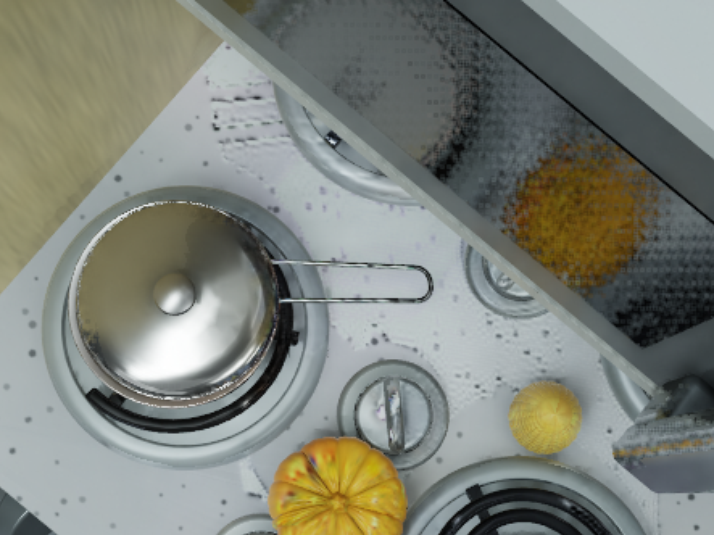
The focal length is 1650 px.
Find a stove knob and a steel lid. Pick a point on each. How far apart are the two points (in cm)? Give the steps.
Stove knob: at (405, 408), depth: about 77.4 cm
Steel lid: at (149, 274), depth: about 72.4 cm
Difference in the image plane: about 12.8 cm
Depth difference = 77.4 - 72.4 = 5.0 cm
Total distance = sqrt(difference in the image plane^2 + depth difference^2) = sqrt(12.8^2 + 5.0^2) = 13.7 cm
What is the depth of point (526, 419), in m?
0.762
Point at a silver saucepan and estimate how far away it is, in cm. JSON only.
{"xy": [95, 369], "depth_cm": 72.8}
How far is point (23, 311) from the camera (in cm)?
78.0
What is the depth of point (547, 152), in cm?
36.9
